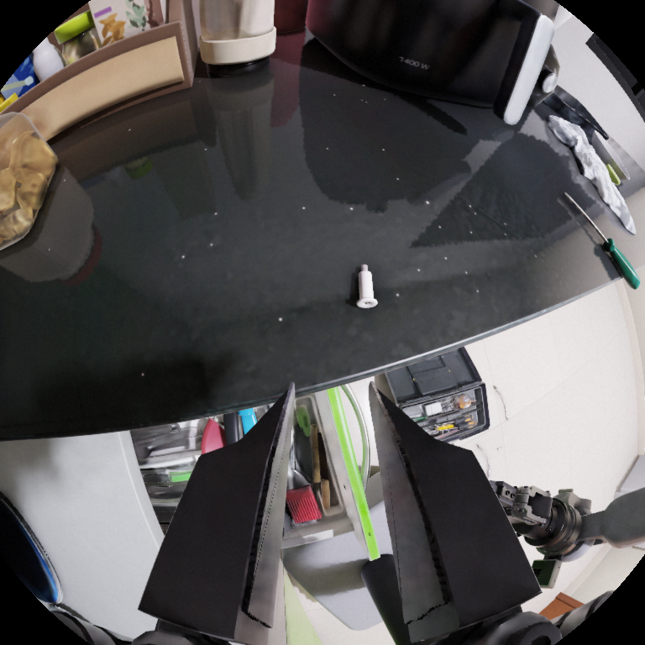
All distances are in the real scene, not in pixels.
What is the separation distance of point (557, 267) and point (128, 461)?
0.456 metres

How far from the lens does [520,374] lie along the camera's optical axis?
1.095 m

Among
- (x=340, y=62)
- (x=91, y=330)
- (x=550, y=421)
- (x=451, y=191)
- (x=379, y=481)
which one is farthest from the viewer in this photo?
(x=550, y=421)

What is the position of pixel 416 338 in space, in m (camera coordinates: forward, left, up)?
(0.146, -0.052, -0.009)

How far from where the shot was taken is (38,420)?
101mm

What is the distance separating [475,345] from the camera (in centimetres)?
108.8

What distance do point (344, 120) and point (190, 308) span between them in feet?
0.616

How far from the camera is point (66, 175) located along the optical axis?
14.0 cm

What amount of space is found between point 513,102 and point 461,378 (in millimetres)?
993

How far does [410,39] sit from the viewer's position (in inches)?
5.40

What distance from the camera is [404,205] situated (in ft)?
0.548

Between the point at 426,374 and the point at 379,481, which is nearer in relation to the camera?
the point at 379,481

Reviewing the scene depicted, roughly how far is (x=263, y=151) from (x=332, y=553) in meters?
0.904

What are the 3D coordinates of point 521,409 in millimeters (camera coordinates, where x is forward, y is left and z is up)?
(1055, -980, -429)

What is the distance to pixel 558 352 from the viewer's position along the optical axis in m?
1.170

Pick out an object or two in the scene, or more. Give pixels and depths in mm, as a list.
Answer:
- white rag (577,146): 262 mm
- green drawer (355,520): 284 mm
- white sleeve screw (365,282): 141 mm

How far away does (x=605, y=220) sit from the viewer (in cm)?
23.9

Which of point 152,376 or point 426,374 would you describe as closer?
point 152,376
